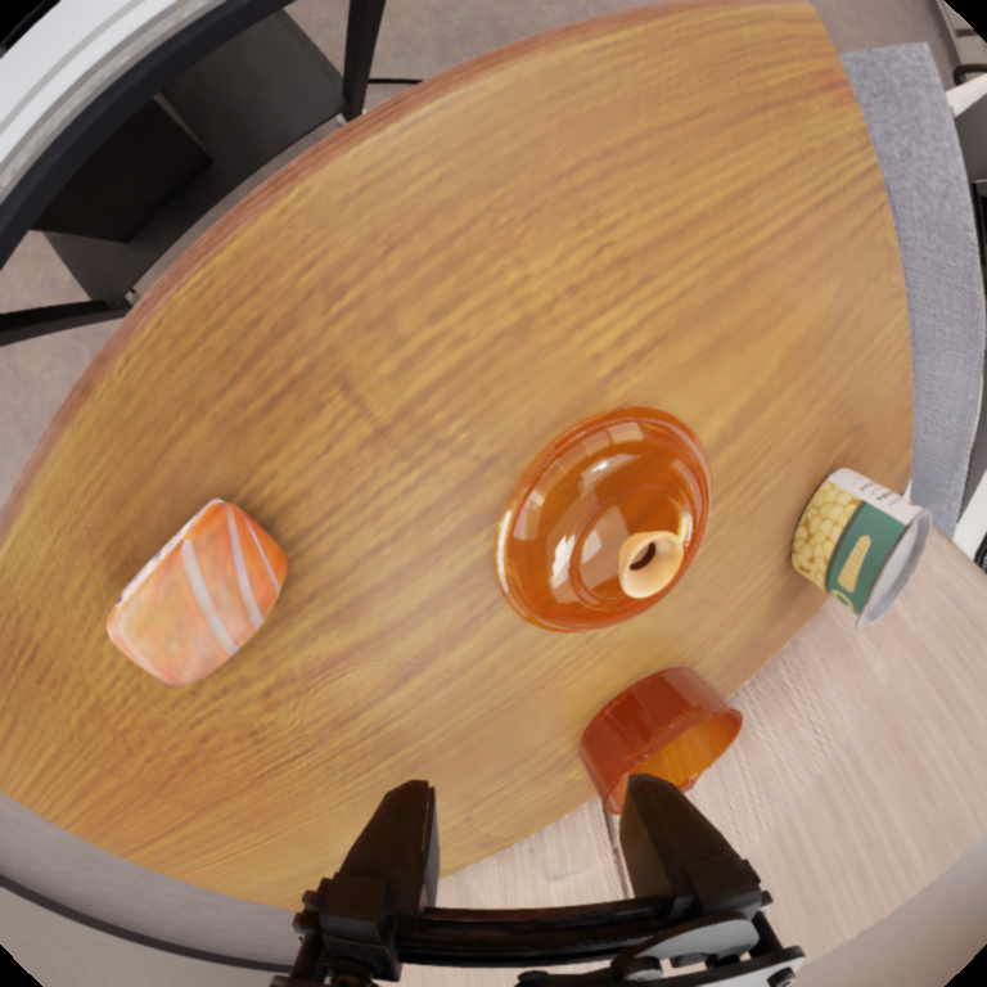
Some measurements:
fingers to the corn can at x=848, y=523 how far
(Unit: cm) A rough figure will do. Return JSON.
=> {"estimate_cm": 19}
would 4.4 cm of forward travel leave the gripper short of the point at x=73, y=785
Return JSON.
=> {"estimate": false}
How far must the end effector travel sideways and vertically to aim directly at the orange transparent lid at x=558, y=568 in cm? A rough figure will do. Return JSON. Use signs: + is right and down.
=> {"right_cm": 1, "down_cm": -6}
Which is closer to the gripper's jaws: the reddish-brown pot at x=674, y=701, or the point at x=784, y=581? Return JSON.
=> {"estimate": "reddish-brown pot"}
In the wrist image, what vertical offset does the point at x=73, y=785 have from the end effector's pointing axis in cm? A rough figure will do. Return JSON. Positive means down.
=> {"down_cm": 6}
